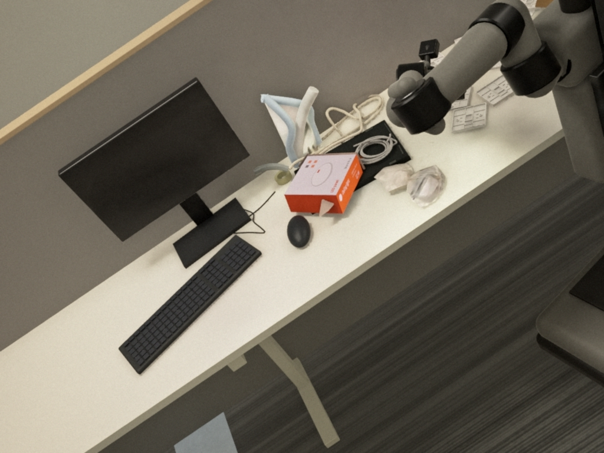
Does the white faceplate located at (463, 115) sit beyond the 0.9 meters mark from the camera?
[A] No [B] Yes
B
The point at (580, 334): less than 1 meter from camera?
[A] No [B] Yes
A
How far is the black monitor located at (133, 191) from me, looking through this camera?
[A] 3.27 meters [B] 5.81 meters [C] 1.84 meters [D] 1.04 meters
C
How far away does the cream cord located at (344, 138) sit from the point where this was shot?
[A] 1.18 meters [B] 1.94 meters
B
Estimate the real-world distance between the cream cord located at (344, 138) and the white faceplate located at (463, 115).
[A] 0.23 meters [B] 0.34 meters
B
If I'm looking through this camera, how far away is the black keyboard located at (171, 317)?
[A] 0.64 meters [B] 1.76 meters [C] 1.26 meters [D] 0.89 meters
B
